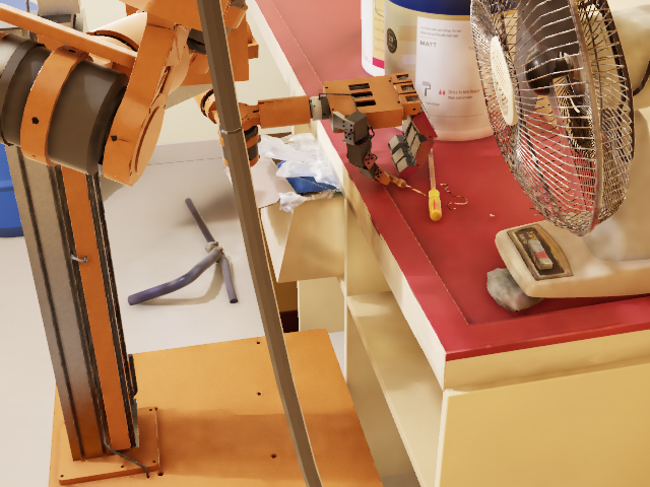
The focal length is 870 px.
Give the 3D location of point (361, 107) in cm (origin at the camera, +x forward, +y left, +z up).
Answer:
(150.4, -6.2, 23.7)

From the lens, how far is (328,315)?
2.514 meters

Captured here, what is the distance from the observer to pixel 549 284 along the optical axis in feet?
4.068

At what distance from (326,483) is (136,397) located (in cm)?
47.2

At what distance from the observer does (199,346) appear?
199.8 centimetres

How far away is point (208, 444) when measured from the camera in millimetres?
1730

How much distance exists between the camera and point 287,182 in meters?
1.750

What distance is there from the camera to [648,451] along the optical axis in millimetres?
1348

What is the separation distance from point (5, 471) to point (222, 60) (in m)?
2.092

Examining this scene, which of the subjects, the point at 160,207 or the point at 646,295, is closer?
the point at 646,295

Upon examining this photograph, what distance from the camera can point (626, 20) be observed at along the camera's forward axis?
1107 mm

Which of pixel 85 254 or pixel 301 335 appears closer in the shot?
pixel 85 254

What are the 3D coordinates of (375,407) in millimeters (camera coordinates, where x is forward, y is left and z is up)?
(1950, -113, -368)

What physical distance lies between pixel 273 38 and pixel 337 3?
36.6cm

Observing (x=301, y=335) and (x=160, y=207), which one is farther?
(x=160, y=207)

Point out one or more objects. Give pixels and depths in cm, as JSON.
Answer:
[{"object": "grey stone", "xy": [502, 287], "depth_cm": 127.4}, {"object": "long brown strip", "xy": [271, 317], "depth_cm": 28.5}, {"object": "long yellow handled screwdriver", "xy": [433, 206], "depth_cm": 148.9}]

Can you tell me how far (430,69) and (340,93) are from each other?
0.251 metres

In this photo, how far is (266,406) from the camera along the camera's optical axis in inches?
71.86
